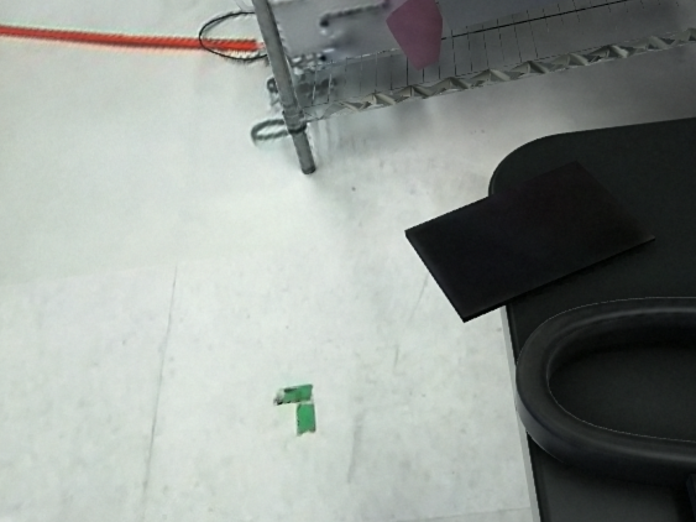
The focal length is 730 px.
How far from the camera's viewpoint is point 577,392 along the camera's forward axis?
12.1 centimetres

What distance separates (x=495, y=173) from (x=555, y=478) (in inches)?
2.75

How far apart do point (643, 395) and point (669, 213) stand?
0.042m

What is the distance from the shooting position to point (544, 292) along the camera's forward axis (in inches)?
5.34

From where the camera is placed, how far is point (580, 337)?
12.0 centimetres

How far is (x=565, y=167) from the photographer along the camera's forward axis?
0.504 ft

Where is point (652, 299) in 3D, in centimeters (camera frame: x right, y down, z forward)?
(5.0, 0.6, 11.9)

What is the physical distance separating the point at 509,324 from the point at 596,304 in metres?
0.017

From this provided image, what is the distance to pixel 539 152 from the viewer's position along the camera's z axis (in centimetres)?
16.1

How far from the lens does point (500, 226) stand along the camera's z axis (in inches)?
5.73

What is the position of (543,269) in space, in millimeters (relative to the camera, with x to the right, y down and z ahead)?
(37, 1, 136)

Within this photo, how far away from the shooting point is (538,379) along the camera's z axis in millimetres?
113

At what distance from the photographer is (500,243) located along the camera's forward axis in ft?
0.468

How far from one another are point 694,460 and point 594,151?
0.252ft

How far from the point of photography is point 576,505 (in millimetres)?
109

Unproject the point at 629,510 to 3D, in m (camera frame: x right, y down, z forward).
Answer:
(0.042, 0.037, 0.107)

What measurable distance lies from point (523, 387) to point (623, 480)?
19 millimetres

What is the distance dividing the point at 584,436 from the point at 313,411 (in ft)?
2.782
